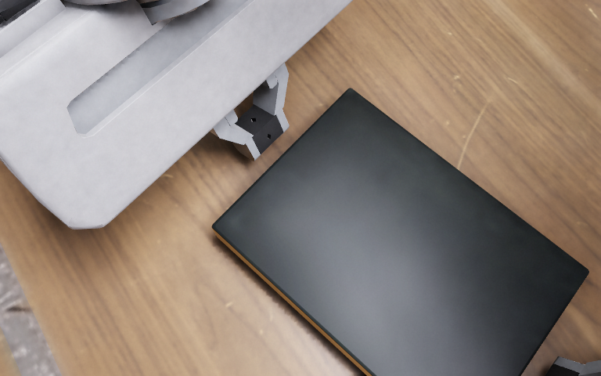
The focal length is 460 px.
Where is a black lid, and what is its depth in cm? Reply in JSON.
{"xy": [435, 282], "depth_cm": 23.1}
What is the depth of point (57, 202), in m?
0.174
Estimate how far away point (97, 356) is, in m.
0.234
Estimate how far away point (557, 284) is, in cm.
23.3
